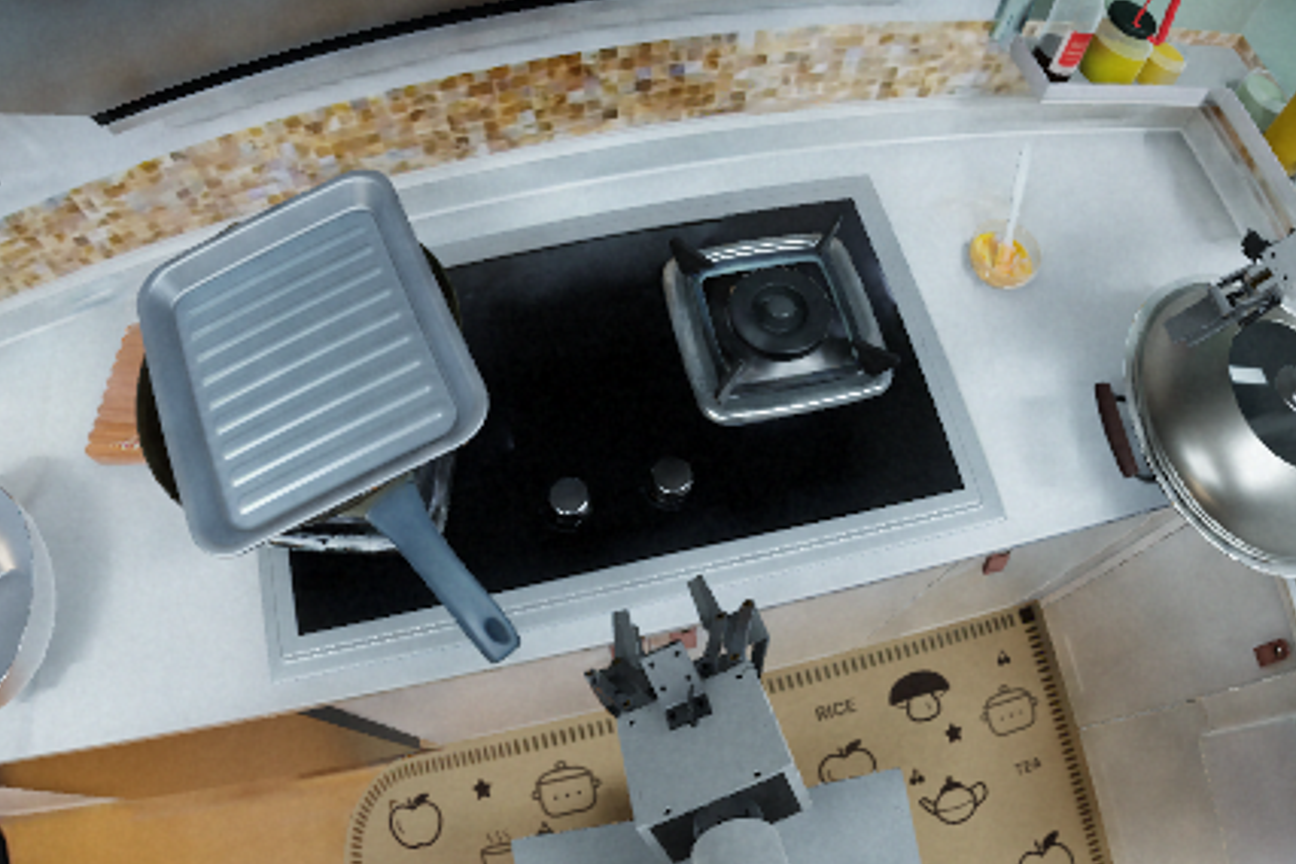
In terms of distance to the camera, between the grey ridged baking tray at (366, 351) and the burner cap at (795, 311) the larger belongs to the burner cap.
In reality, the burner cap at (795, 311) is 12 centimetres wide.
